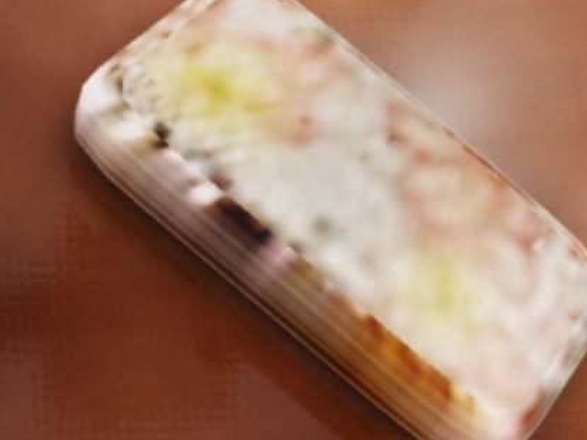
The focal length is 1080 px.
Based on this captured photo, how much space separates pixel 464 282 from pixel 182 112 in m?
0.06

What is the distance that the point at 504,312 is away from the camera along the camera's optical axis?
19.9cm

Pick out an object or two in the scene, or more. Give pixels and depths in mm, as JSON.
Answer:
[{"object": "floral rounded box", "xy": [429, 242], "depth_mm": 201}]

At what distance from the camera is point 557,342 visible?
200 mm

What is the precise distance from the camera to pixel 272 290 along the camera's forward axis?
0.642 feet

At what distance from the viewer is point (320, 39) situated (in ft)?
0.71

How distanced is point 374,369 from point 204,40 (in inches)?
2.79

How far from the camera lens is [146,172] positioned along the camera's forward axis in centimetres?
19.5

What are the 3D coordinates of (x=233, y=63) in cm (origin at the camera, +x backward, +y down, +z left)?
(-20.8, -3.0, 1.2)

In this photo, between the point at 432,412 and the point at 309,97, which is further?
the point at 309,97

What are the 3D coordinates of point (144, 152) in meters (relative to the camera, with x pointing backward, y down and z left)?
(-0.194, -0.012, 0.027)

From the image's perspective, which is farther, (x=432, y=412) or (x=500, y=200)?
(x=500, y=200)

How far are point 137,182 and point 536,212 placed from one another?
0.256ft

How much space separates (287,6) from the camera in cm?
22.0

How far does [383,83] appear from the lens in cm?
21.7

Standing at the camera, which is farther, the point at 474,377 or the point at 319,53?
the point at 319,53

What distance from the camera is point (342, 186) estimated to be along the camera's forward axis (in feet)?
0.66

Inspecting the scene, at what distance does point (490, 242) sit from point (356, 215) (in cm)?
2.7
